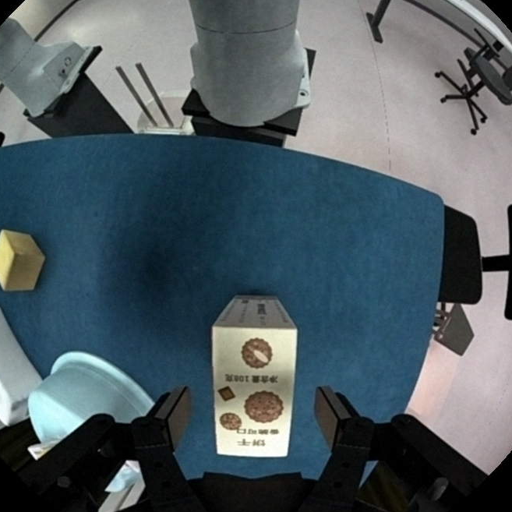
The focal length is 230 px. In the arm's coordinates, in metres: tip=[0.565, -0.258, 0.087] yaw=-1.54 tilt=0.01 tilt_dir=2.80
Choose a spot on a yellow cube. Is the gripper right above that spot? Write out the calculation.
Yellow cube: pixel (15, 271)
Where the gripper would land: (252, 399)
Gap right in the image ≈ -0.362 m
Gap up in the image ≈ 0.058 m
Image right, in the arm's axes = (cos(yaw), sin(yaw)) = (cos(-1.54), sin(-1.54)) = (0.031, -1.000)
Image up, in the arm's axes = (-sin(yaw), cos(yaw)) = (1.000, 0.031)
Move = gap right * image right + gap up * image up = -0.362 * (0.031, -1.000) + 0.058 * (1.000, 0.031) = (0.047, 0.364) m
New position = tip + move = (0.565, -0.258) + (0.047, 0.364) = (0.612, 0.106) m
Distance to move = sqrt(0.047^2 + 0.364^2) = 0.367 m
Lined up (within 0.02 m)? 0.367 >= 0.02, so no
